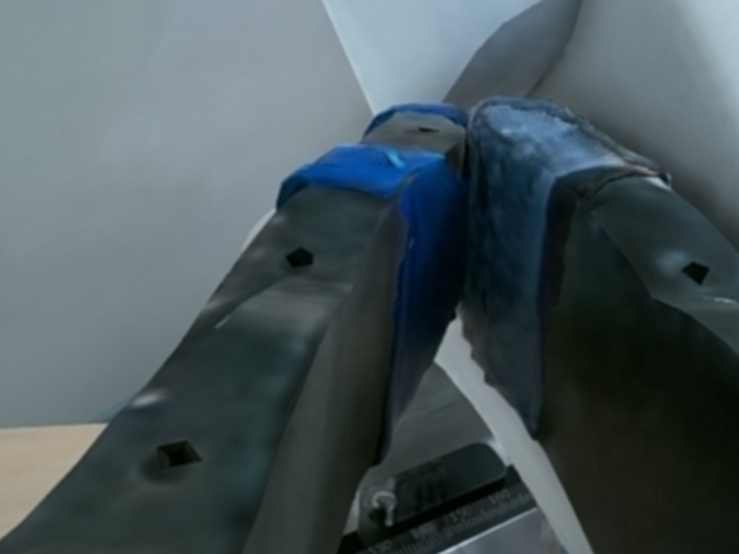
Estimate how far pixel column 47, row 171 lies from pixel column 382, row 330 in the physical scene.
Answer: 1.083 m
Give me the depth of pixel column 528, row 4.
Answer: 0.105 m
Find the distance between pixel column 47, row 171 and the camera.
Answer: 1.122 m
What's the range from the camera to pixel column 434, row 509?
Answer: 0.250 m
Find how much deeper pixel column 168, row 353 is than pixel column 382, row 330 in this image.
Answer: 1.322 m
